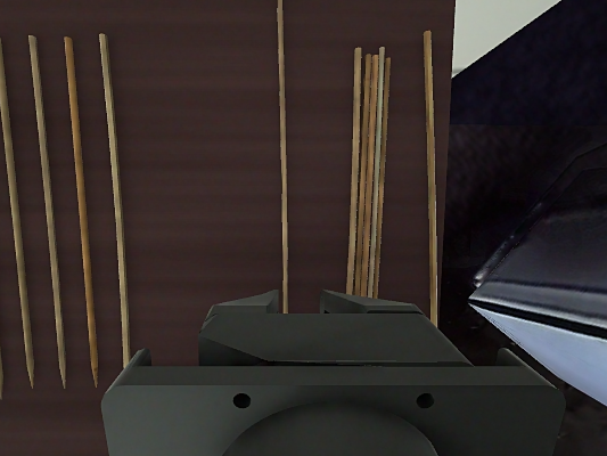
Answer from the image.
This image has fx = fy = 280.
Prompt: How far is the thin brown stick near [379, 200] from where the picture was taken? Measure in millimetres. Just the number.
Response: 182

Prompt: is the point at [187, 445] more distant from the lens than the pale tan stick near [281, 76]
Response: no

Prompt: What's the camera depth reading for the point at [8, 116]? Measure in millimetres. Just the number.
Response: 155

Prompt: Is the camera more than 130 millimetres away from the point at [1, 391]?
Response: yes

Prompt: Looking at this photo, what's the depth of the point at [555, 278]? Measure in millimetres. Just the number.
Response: 413

